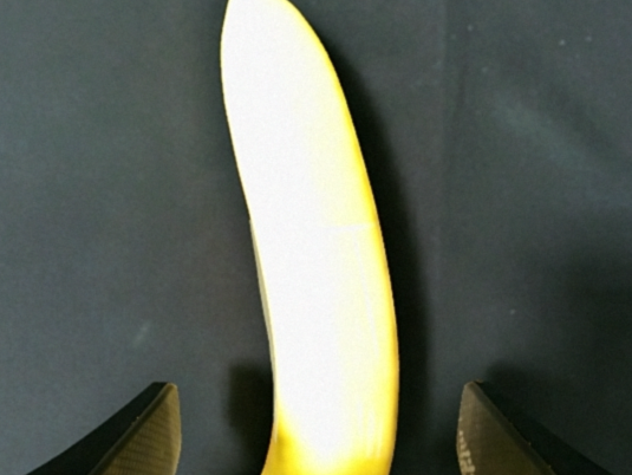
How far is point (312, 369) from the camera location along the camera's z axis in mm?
108

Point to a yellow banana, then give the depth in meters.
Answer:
(326, 415), 0.108 meters

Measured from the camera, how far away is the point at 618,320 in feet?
0.470

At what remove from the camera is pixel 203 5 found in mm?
134

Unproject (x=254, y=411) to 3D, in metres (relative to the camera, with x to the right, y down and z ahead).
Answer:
(-0.019, 0.054, 0.147)

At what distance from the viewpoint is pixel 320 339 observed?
10.6 centimetres

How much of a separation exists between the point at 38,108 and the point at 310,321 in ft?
0.327

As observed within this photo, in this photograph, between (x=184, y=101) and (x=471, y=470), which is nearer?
(x=471, y=470)

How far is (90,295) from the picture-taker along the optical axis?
143mm

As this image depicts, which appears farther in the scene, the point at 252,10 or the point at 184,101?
the point at 184,101

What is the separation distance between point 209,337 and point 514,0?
12.7 centimetres

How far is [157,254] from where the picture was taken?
14.2 centimetres

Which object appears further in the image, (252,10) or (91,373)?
(91,373)

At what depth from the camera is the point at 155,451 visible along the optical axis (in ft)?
0.335

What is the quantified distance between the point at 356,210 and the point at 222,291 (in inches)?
2.15

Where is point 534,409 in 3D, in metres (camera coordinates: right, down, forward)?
(0.066, 0.052, 0.146)

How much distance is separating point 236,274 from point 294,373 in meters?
0.042

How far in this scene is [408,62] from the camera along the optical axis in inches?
5.32
